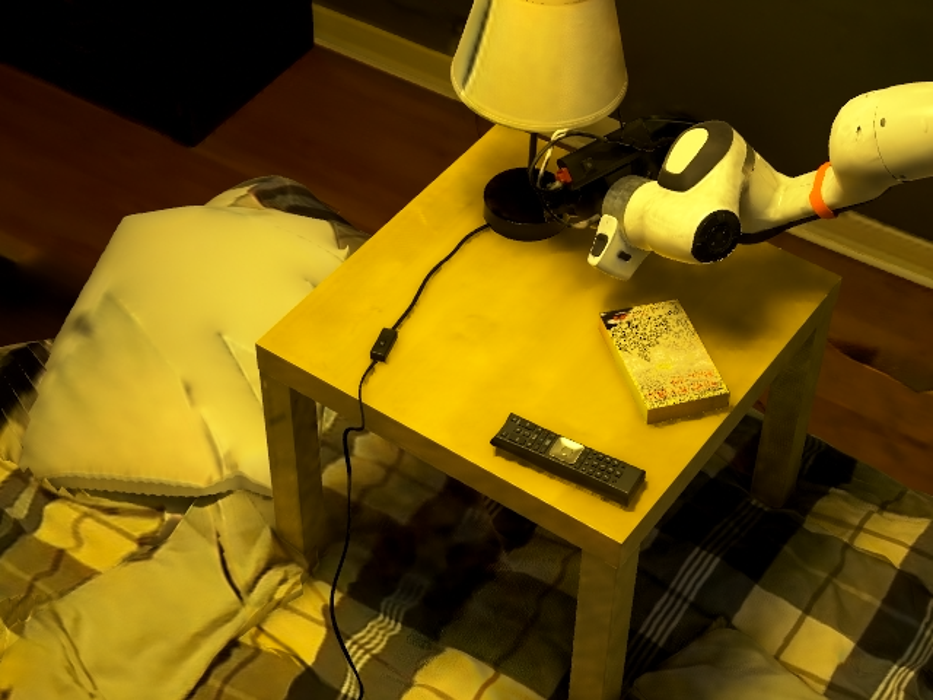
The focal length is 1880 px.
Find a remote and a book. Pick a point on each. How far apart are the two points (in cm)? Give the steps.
Remote: pixel (560, 448), depth ≈ 223.5 cm
Book: pixel (662, 340), depth ≈ 235.5 cm
Difference in the image plane ≈ 18.6 cm
Depth difference = 235.5 − 223.5 = 12.0 cm
Straight-line distance = √(difference in the image plane² + depth difference²) = √(18.6² + 12.0²) = 22.1 cm
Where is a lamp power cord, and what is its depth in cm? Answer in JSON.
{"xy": [381, 350], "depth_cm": 235.7}
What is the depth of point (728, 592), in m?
2.583
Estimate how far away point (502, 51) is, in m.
2.269
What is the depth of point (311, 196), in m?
3.214
